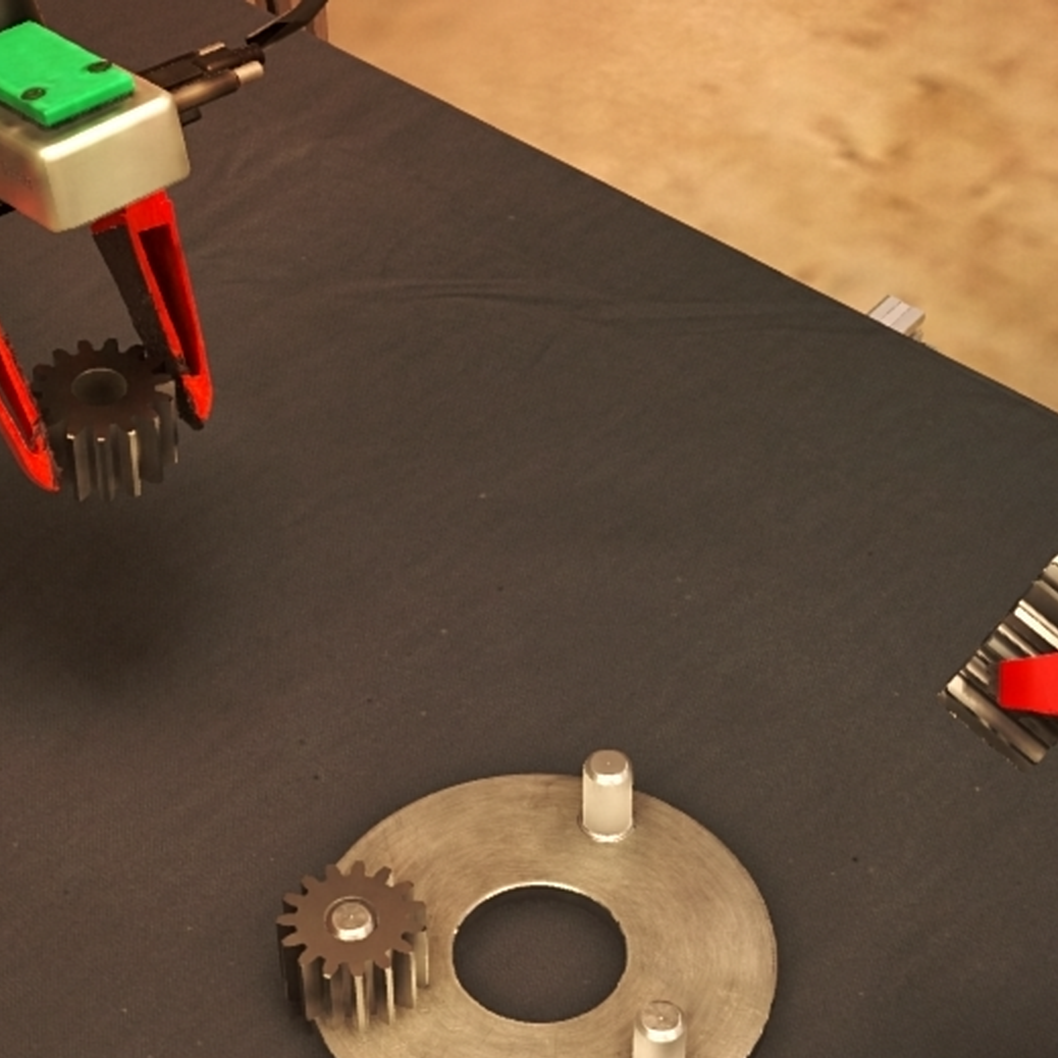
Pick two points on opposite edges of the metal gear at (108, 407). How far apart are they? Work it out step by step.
Actual size ≈ 4.8 cm
Endpoints: (88, 340), (136, 496)
Size in the image = √((136 − 88)² + (496 − 340)²) = 163 px
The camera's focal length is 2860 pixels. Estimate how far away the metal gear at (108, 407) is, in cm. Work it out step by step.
Distance = focal length × actual size ÷ size in the image = 2860 × 4.8 ÷ 163 = 84.2 cm
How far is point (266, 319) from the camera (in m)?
1.046
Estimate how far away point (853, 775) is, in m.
0.882
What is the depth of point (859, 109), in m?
2.648
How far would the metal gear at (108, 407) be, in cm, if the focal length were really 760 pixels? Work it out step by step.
Distance = focal length × actual size ÷ size in the image = 760 × 4.8 ÷ 163 = 22.4 cm
